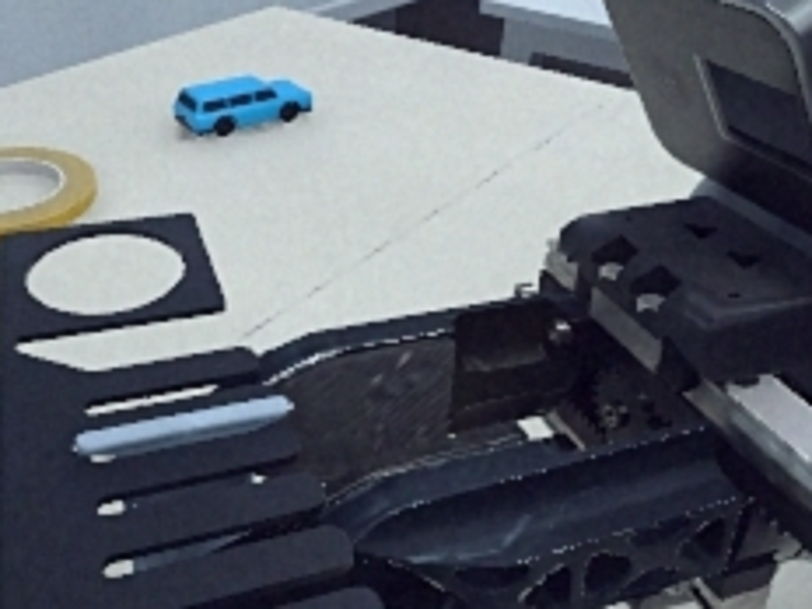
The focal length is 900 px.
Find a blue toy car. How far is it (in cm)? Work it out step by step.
Position in the image: (215, 110)
Edge pixels: (175, 117), (307, 91)
Size in pixels = sqrt((307 - 175)^2 + (117 - 91)^2) = 135 px
True size: about 10.5 cm
Depth = focal length * true size / size in pixels = 900 * 10.5 / 135 = 70.0 cm
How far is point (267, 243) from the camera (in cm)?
53.2
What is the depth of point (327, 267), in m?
0.509
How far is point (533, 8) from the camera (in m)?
1.097
